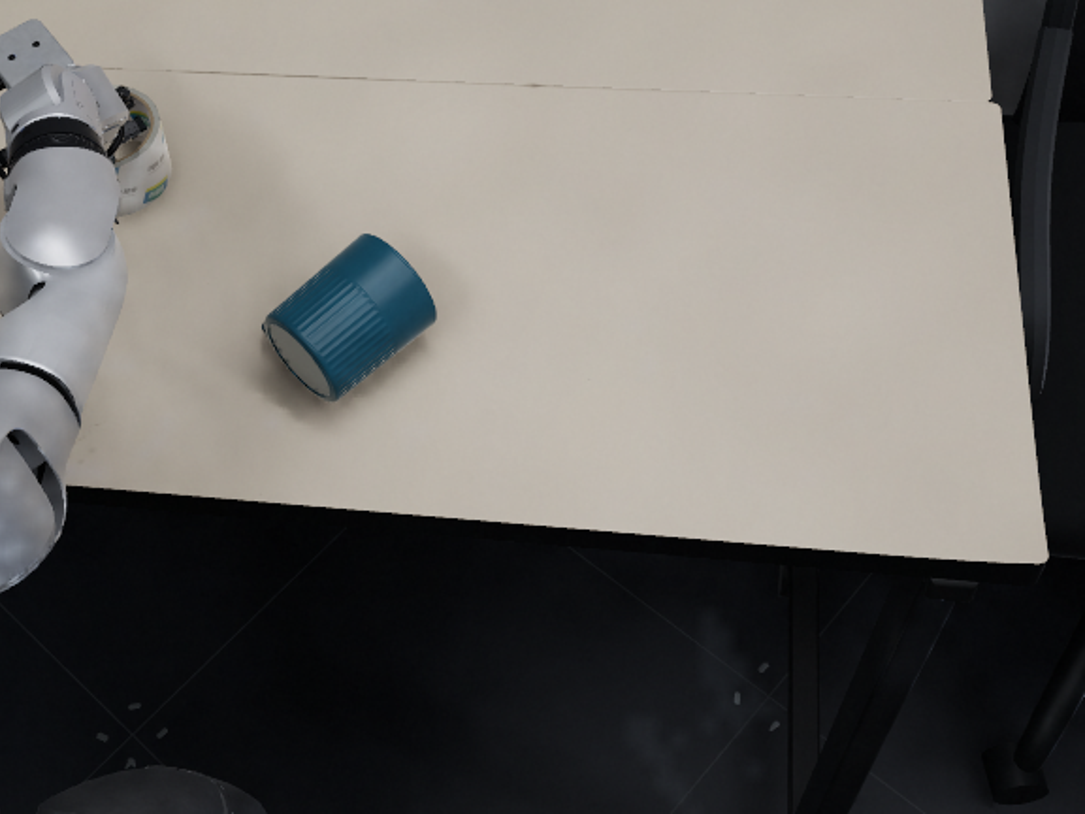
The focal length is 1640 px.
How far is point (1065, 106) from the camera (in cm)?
159.0
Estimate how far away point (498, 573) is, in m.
1.92
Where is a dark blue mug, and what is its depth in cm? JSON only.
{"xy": [364, 283], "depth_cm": 110.6}
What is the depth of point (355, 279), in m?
1.11
